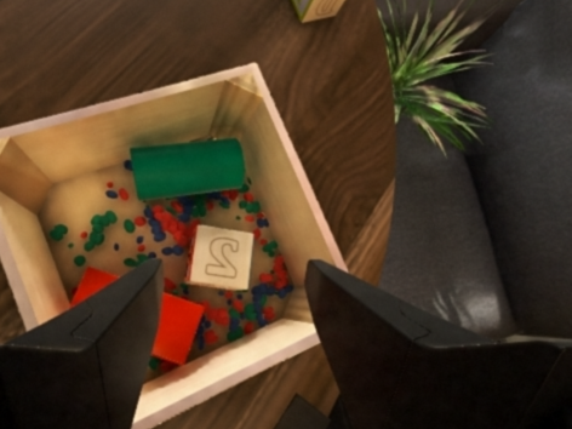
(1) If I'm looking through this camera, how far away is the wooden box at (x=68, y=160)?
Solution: 157mm.
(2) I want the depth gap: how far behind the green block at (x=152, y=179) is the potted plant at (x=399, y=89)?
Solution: 805mm.
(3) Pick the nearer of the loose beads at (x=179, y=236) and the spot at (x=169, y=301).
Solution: The spot at (x=169, y=301).
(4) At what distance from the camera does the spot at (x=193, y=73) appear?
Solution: 224mm.
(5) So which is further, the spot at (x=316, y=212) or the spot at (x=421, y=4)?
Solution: The spot at (x=421, y=4).
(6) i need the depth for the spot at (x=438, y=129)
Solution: 978mm.
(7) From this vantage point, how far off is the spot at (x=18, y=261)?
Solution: 115mm.
